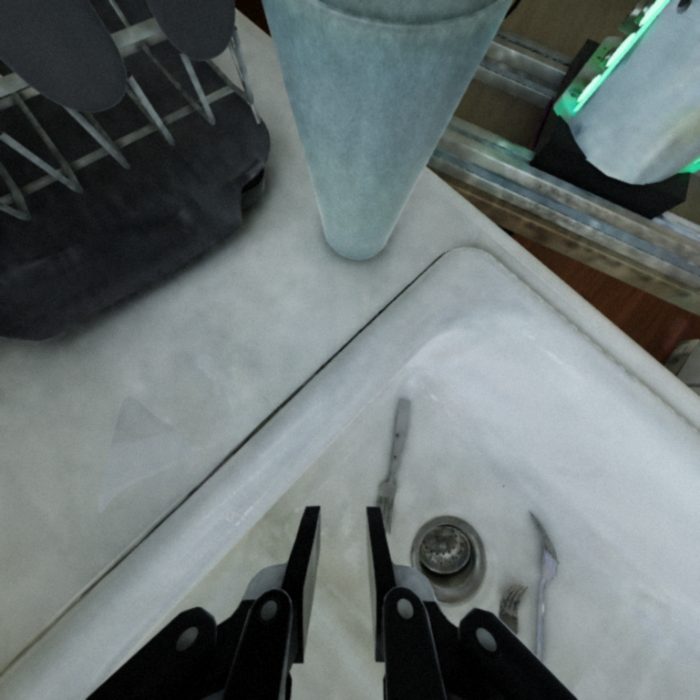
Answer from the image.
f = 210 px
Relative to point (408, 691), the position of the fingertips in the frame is higher.
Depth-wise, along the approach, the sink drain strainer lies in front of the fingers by 25.3 centimeters.
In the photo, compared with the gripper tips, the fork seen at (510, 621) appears lower.
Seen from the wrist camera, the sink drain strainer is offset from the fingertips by 16.7 centimeters right.
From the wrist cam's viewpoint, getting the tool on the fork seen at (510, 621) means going down.
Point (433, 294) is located 15.8 centimeters from the end effector's fingertips.
